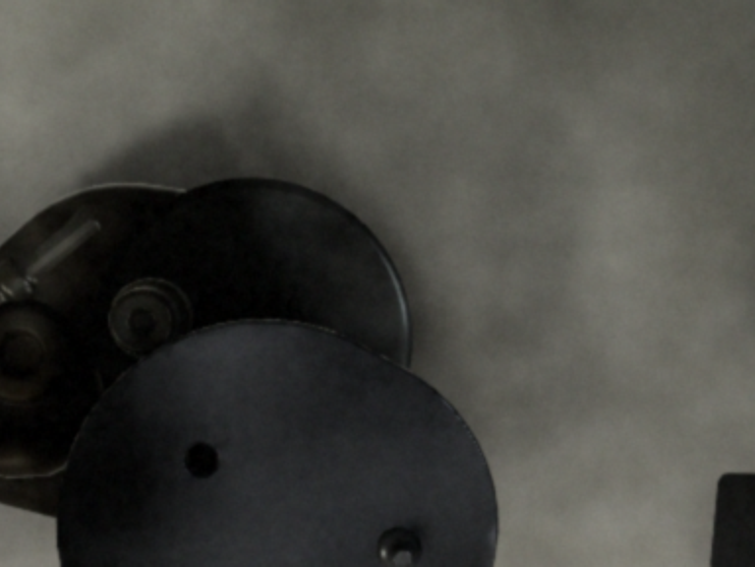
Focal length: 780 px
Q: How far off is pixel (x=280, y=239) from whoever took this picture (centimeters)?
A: 11.3 centimetres
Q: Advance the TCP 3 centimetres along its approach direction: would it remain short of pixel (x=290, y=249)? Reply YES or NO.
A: NO
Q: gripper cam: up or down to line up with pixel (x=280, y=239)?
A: up
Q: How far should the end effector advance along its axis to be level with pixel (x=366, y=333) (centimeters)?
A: 1.3 centimetres
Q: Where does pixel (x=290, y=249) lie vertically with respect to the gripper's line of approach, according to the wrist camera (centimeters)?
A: up 3.5 centimetres
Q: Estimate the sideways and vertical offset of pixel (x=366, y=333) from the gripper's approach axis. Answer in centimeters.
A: right 0.5 centimetres; up 2.2 centimetres
